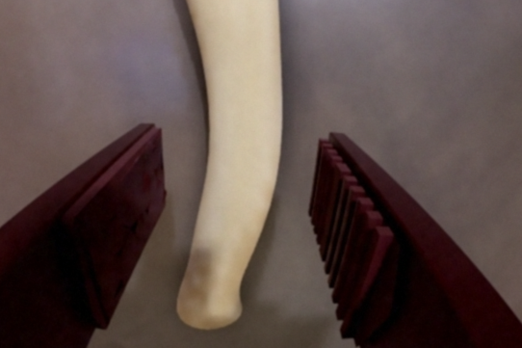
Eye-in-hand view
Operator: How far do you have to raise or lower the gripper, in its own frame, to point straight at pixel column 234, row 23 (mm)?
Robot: 36 up
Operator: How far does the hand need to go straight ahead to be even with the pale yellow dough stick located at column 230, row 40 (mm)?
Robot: 23
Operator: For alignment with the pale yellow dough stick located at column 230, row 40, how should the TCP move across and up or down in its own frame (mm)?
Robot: 4 to the left, then 31 up
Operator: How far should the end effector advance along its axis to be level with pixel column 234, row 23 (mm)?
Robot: 23
